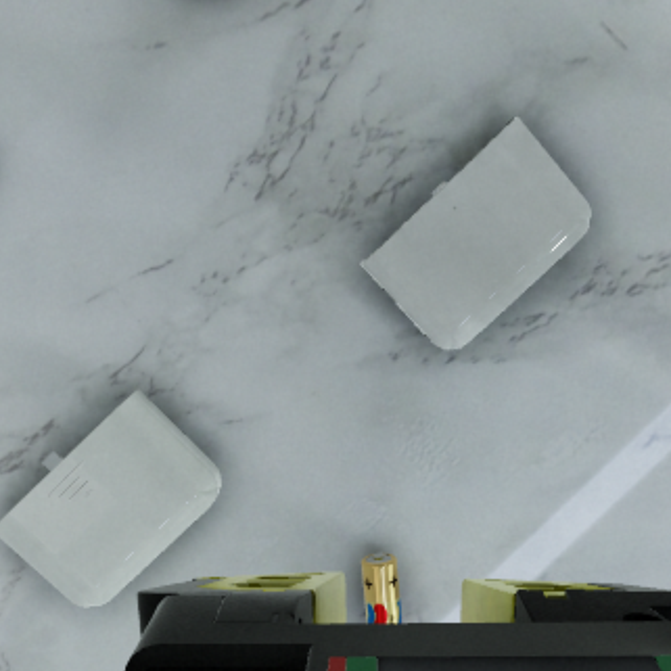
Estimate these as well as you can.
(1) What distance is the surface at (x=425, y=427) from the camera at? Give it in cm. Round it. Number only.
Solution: 24
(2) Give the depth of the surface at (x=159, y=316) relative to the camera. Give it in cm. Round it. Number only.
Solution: 24
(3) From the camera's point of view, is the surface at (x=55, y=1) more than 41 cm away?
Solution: no
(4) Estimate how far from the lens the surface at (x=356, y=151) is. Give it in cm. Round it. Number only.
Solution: 24
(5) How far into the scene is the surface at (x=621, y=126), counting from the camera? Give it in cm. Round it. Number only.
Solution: 24
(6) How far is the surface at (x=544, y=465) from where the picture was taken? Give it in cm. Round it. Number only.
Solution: 25
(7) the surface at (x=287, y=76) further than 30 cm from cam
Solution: no
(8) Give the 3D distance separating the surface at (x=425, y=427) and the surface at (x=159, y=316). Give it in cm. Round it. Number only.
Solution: 8
